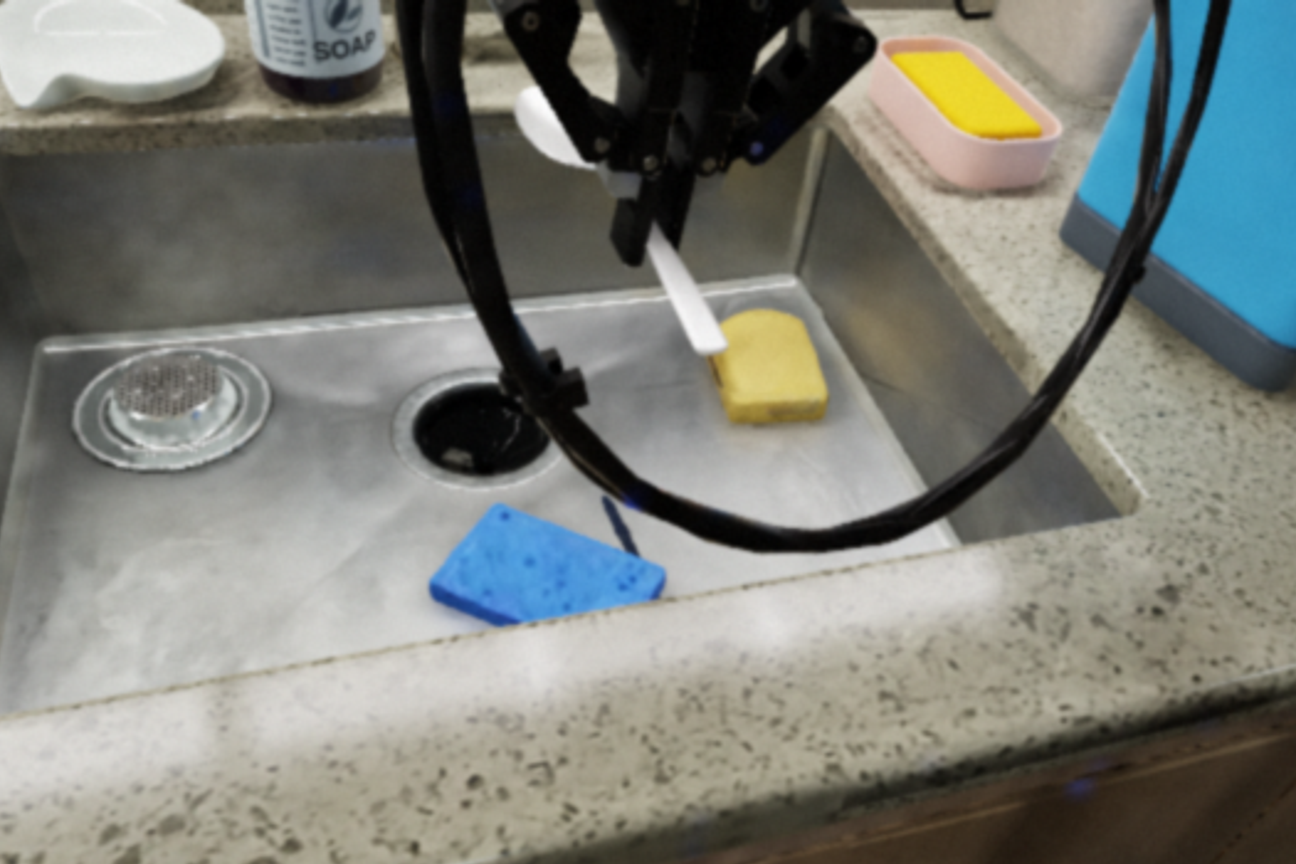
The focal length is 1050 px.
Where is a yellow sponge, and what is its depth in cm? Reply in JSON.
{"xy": [778, 344], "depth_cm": 73.6}
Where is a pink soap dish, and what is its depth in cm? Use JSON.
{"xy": [983, 174], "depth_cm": 63.4}
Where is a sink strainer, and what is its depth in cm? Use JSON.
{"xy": [191, 383], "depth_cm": 64.2}
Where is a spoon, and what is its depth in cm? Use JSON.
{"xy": [665, 265], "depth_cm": 36.9}
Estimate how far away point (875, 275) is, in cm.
69.5
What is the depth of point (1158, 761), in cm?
50.5
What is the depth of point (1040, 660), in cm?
39.3
